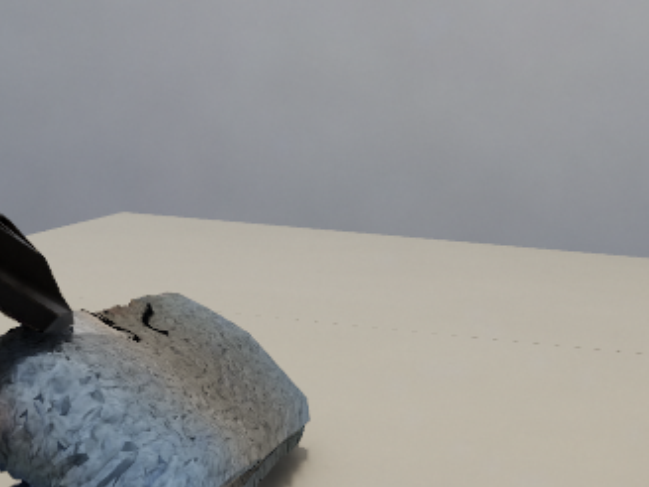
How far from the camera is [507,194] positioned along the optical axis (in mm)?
1610

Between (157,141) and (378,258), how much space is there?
2.410 feet

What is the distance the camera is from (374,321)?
2.256 ft

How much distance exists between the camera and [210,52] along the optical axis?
164.1cm

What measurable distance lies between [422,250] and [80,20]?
811 millimetres

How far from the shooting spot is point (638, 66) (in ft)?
5.145

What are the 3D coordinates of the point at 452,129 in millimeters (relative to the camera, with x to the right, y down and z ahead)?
(198, -176, 1610)

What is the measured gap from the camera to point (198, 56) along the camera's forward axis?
64.71 inches

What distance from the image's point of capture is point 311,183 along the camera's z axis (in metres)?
1.644

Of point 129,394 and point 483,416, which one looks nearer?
point 129,394

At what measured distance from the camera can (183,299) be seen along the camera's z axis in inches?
15.21

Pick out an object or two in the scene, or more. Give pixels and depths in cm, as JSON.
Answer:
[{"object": "blue rag", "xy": [171, 434], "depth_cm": 25.8}]

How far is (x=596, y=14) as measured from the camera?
5.143 feet

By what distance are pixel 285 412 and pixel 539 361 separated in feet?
0.920

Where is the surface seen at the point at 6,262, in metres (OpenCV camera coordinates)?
(-0.073, 0.004, 0.241)

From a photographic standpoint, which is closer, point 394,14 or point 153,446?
point 153,446

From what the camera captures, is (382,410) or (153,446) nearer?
(153,446)

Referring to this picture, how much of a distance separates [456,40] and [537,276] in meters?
0.699
